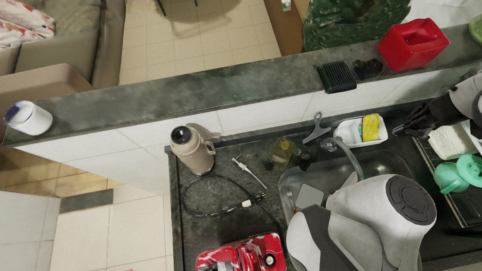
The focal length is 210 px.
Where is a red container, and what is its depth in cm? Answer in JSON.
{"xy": [403, 48], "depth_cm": 58.8}
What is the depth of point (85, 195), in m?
1.78
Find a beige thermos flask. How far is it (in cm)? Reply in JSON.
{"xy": [191, 157], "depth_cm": 64.6}
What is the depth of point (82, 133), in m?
0.63
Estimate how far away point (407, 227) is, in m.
0.27
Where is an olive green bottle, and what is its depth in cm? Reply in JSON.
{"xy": [279, 156], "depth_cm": 78.8}
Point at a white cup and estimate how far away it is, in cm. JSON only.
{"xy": [37, 124], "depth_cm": 59.4}
